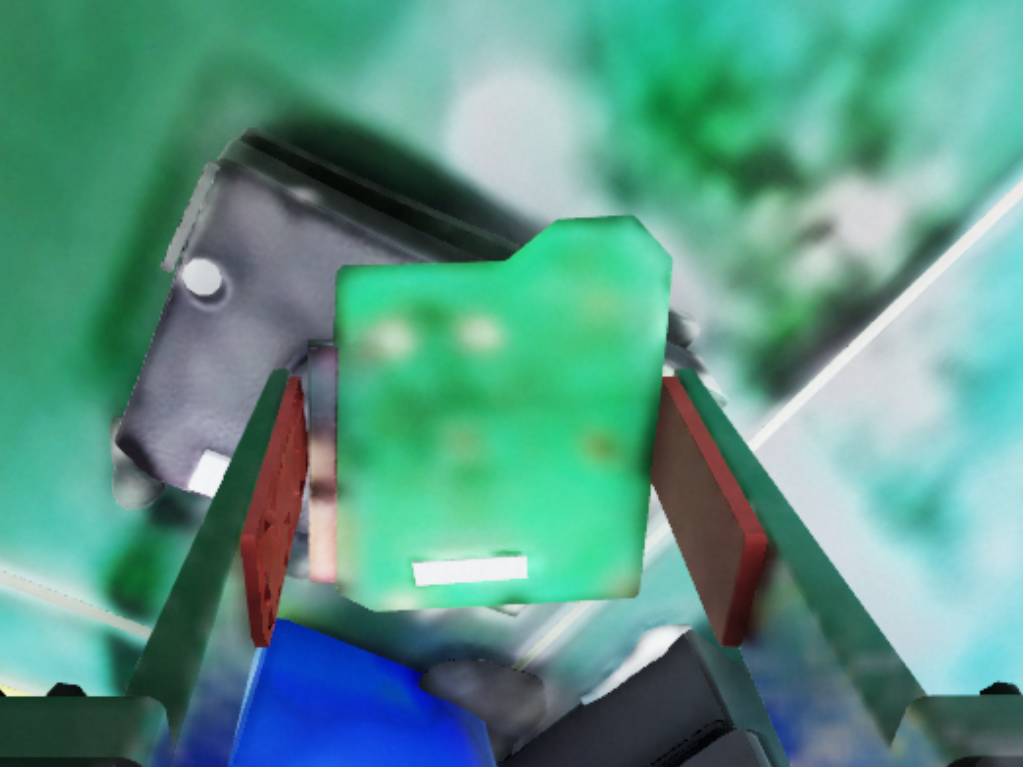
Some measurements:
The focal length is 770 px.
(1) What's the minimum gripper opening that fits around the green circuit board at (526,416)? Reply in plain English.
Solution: The green circuit board at (526,416) has a width of 2.5 inches.
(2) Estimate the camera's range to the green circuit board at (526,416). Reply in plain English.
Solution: The distance between the lens and the green circuit board at (526,416) is 5.5 inches.
